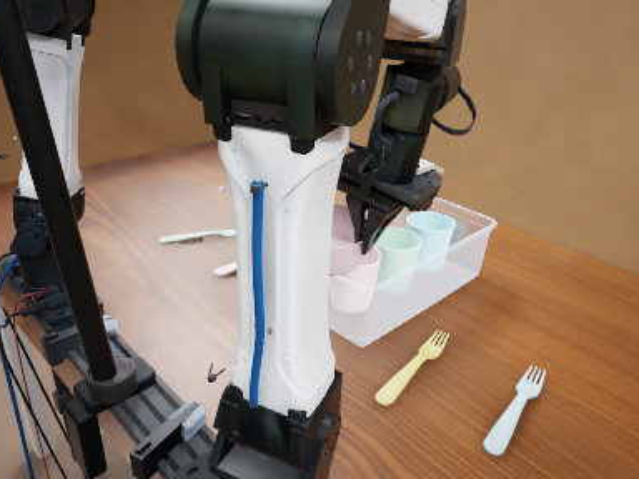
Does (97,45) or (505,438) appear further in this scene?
(97,45)

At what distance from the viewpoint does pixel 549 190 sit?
3.218ft

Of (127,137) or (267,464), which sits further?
(127,137)

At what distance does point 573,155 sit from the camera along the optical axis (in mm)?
932

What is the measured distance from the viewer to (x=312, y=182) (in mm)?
288

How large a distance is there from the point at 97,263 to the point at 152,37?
25.97 inches

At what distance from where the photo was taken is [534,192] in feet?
3.292

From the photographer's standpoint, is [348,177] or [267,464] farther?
[348,177]

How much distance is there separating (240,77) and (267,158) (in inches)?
1.70

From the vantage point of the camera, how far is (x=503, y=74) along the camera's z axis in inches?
38.78

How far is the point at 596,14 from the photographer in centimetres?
84.4

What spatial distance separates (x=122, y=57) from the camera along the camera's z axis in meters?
1.250

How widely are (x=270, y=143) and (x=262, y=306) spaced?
100mm

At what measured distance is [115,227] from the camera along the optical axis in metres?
0.997

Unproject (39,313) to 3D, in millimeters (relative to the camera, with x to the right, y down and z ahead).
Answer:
(-363, 96, 703)

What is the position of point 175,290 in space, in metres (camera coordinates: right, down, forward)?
(-0.216, 0.076, 0.814)

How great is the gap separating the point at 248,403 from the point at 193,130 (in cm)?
118.8

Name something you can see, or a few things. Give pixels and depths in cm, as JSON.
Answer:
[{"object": "clear plastic container", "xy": [353, 320], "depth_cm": 69.0}, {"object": "green fork", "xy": [188, 237], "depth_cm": 95.1}, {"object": "light blue fork", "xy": [496, 446], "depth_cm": 55.6}, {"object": "yellow fork", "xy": [405, 373], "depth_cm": 64.8}]
